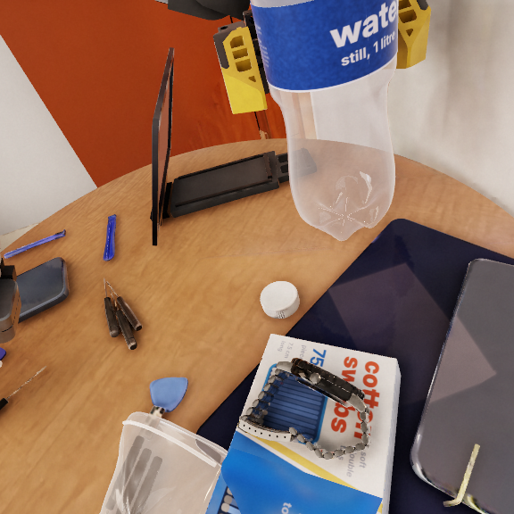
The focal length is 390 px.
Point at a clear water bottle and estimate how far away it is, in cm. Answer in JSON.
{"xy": [324, 111], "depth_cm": 24.8}
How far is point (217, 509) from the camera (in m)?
0.200
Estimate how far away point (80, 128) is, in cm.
162.5
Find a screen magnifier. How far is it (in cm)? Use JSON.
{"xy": [220, 185], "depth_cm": 44.5}
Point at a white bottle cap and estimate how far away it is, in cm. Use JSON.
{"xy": [277, 293], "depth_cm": 31.0}
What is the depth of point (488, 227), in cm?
31.2
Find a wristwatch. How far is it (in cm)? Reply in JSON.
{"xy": [337, 386], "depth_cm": 19.2}
